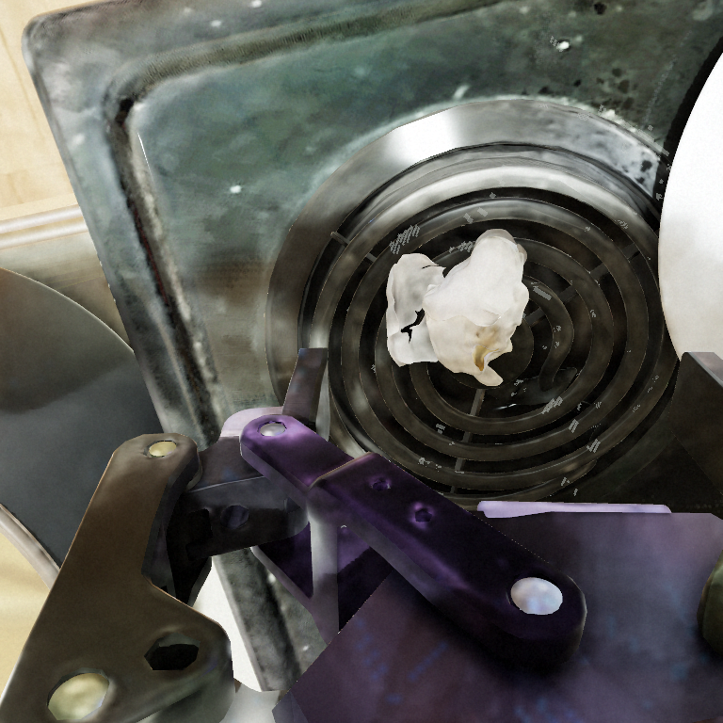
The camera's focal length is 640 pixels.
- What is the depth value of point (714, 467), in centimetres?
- Roughly 14.0 cm from the viewpoint.
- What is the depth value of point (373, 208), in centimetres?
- Roughly 24.8 cm from the viewpoint.
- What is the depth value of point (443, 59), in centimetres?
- Roughly 22.4 cm from the viewpoint.
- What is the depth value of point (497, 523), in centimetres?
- Roughly 9.6 cm from the viewpoint.
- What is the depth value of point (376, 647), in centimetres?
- Roughly 7.6 cm from the viewpoint.
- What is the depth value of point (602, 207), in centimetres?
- Roughly 23.2 cm from the viewpoint.
